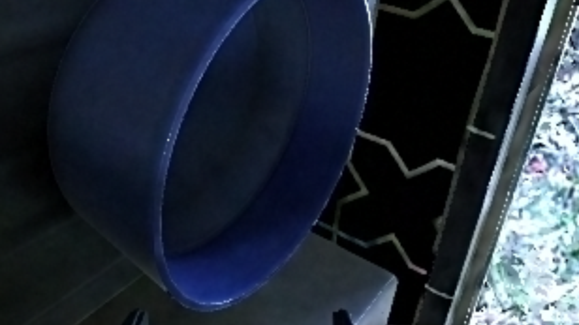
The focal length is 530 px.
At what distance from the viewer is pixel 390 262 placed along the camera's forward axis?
48.4 centimetres

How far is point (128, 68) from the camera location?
0.12 meters

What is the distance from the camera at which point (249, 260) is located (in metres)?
0.19

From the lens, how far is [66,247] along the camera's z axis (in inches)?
6.75

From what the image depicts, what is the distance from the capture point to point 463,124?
1.283 ft

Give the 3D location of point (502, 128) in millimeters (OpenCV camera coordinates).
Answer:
(153, -25, 373)

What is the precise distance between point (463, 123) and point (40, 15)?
32.4 cm

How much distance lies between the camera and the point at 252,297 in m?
0.34

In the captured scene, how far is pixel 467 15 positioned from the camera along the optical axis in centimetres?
35.6

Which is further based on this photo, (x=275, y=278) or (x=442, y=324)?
(x=442, y=324)

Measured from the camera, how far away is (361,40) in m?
0.18

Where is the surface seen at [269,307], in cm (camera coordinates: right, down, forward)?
(-1.2, 8.7, 33.7)

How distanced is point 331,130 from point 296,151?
17mm

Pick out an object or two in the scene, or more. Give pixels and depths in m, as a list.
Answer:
- blue round container [249,49]: 0.168 m

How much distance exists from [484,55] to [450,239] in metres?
0.15

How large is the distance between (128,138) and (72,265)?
7.7cm
